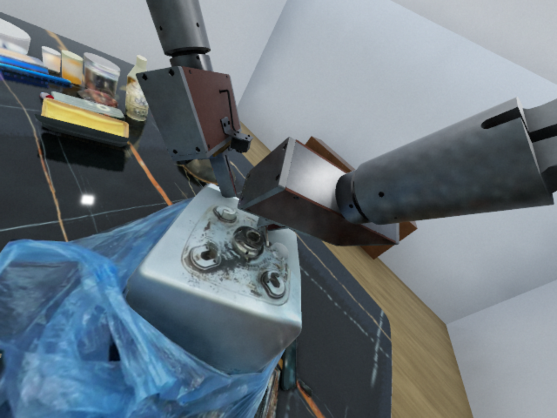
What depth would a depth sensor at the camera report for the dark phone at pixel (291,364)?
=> 0.378m
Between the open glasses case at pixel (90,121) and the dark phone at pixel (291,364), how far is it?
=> 0.788m
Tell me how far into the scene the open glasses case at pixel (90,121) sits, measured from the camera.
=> 0.528m
